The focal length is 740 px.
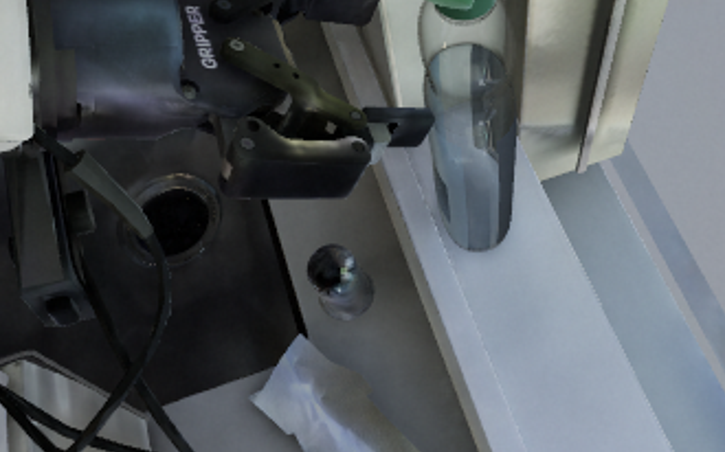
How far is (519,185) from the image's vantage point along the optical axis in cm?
52.8

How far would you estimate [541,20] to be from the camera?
46.1cm

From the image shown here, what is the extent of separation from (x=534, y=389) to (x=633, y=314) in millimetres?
176

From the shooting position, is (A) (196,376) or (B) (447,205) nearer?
(B) (447,205)

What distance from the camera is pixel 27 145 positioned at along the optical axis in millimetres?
318

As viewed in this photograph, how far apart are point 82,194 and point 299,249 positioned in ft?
1.01

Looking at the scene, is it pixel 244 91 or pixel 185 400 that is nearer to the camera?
pixel 244 91

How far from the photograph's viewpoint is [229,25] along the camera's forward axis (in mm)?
333

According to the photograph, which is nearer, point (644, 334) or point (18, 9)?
point (18, 9)

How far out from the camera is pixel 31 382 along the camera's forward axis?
1.428 feet

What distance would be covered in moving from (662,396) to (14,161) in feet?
1.55

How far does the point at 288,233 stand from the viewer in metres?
0.65

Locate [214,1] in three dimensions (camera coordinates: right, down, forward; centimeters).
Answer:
(-6.3, -9.7, 32.9)

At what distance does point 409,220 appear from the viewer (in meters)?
0.52

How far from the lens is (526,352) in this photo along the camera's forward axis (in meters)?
0.47

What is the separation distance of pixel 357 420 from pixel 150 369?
1.152ft

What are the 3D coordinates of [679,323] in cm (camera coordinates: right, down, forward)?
(25.7, 7.9, 58.2)
